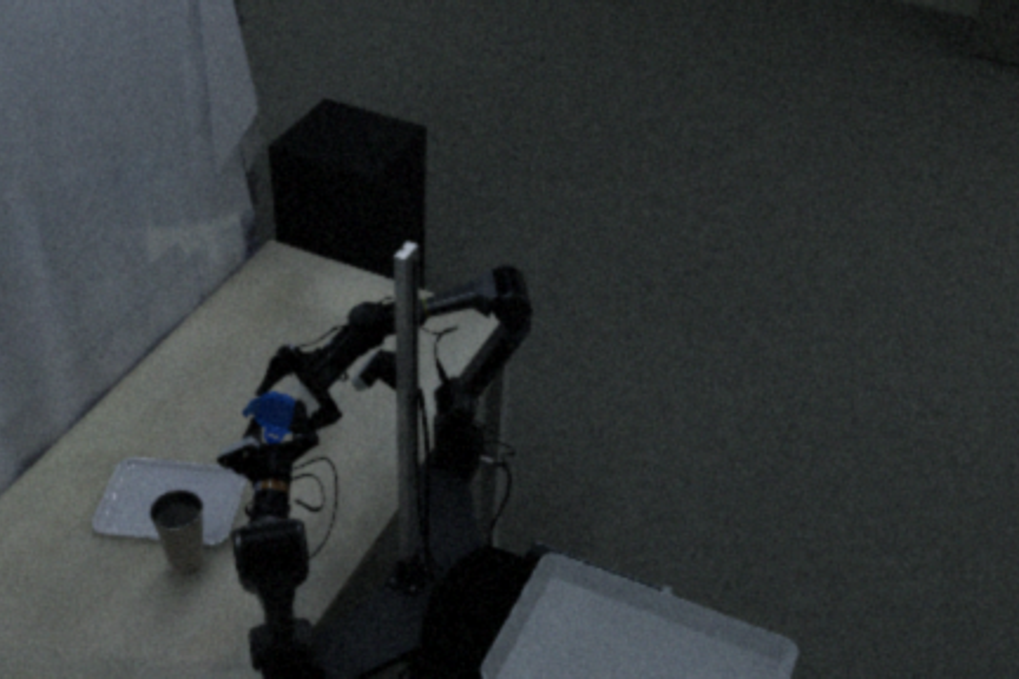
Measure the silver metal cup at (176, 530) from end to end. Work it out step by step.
Physical span ≈ 15.3 cm
Edge pixels: (176, 490), (176, 574)
Apparent span = 574 - 490 = 84 px
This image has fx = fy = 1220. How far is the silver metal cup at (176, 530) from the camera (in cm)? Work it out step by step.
Distance = focal length · physical span / apparent span = 1220 · 15.3 / 84 = 222.2 cm
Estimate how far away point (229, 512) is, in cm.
227.8
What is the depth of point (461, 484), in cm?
231.5
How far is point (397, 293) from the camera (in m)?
1.723
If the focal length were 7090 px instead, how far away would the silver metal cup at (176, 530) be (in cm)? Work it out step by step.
Distance = focal length · physical span / apparent span = 7090 · 15.3 / 84 = 1291.4 cm
